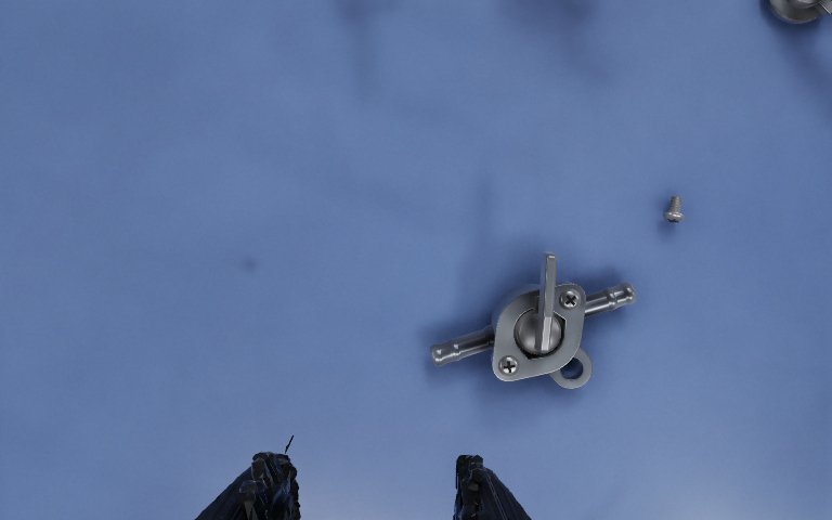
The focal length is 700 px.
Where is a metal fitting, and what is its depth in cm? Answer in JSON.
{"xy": [528, 315], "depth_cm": 17.4}
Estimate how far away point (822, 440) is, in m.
0.195
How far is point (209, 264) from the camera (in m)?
0.188
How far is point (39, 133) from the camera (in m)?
0.184
